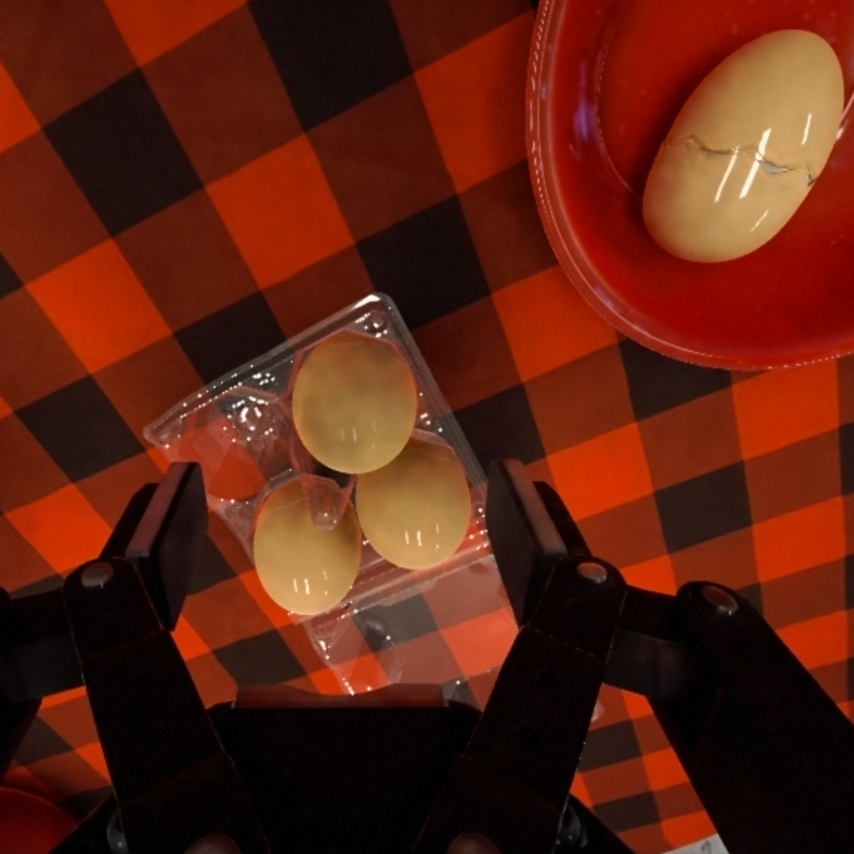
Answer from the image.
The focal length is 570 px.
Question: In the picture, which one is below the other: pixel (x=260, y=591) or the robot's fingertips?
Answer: Pixel (x=260, y=591).

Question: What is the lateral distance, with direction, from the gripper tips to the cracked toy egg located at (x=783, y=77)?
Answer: Right by 0.119m.

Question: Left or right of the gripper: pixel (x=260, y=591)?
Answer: Left.

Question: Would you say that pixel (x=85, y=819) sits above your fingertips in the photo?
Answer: No.

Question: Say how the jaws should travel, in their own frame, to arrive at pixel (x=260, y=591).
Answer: Left by 0.044m / down by 0.130m / forward by 0.089m.

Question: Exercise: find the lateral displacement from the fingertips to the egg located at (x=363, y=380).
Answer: Right by 0.006m.

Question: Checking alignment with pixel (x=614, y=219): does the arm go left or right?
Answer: Right.

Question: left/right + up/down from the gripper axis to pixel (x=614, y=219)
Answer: Right by 0.095m / up by 0.053m.

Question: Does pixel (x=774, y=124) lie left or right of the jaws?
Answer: Right.

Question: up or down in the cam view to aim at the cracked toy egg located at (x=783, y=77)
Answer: Up.

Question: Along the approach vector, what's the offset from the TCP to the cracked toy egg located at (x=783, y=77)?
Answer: 0.051m.

